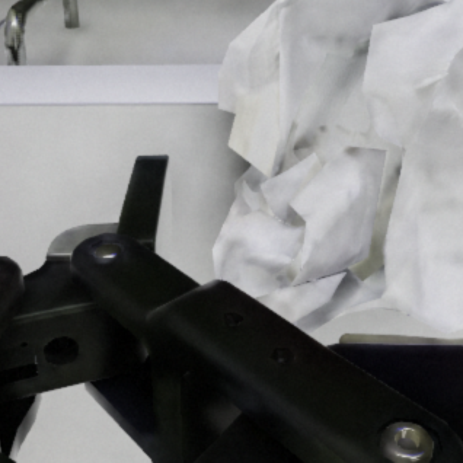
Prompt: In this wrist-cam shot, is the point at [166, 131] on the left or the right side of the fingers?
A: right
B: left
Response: B

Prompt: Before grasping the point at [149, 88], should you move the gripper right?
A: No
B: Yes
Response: A

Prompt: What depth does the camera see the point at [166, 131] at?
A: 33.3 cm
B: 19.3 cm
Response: B

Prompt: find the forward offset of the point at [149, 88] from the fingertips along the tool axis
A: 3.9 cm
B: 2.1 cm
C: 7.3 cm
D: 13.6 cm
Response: A

